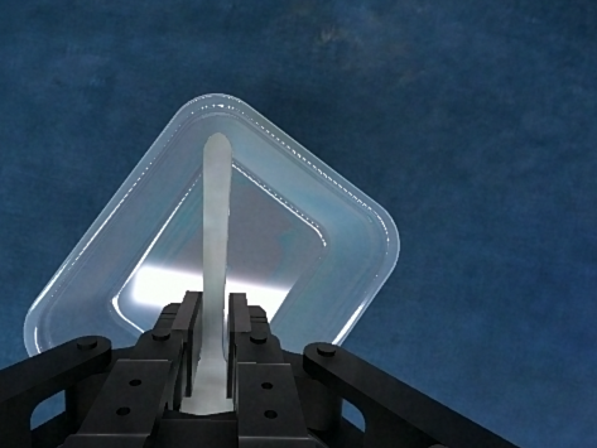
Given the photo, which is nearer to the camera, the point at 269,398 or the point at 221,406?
the point at 269,398

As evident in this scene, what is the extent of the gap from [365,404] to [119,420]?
0.053 metres

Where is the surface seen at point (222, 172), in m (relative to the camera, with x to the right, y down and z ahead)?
(-0.030, -0.020, 0.153)

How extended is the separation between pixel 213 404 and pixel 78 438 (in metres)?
0.094

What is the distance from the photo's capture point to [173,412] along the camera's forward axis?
81 millimetres

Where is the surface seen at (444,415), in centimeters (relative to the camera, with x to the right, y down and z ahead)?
(3.0, 4.0, 8.8)

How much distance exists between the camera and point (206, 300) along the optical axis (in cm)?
14.2

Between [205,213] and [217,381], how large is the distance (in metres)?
0.063

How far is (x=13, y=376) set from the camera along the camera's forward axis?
8.3 cm

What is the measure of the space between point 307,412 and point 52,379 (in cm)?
6.3

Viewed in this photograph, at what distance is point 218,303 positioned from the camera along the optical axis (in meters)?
0.142

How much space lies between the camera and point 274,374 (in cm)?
8.7

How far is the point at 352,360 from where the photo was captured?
10.7cm

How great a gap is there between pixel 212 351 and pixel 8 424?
0.230 ft

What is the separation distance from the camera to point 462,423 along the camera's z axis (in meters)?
0.087

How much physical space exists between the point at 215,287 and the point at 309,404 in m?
0.055

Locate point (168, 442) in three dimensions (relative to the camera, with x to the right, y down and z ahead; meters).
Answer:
(-0.024, 0.040, 0.071)

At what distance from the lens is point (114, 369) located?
0.268 feet

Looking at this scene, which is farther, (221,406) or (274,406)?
(221,406)

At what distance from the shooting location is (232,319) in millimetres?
126
